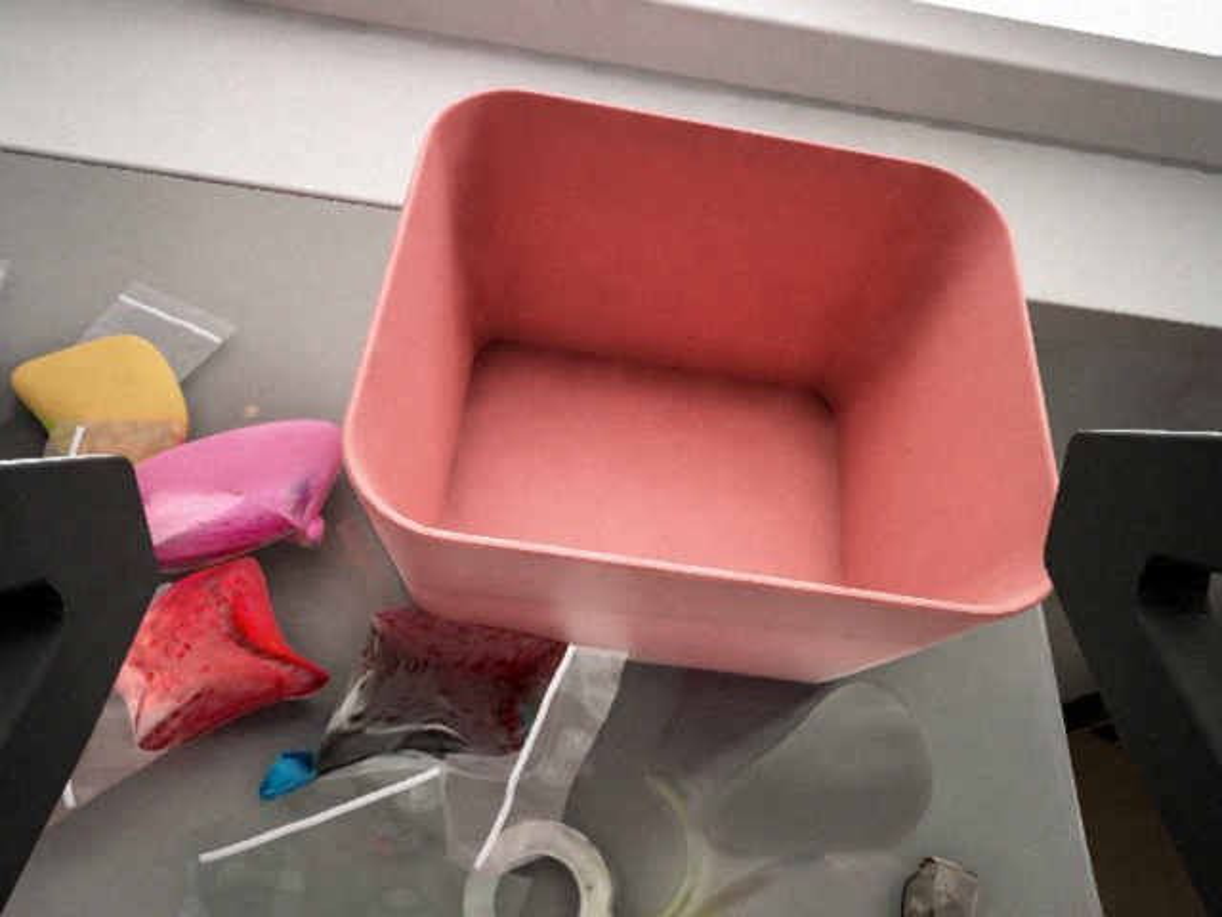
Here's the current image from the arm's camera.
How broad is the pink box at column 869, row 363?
17.4 centimetres
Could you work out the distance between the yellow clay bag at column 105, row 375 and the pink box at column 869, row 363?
26.8 centimetres
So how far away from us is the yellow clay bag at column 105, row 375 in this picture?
29.8 centimetres
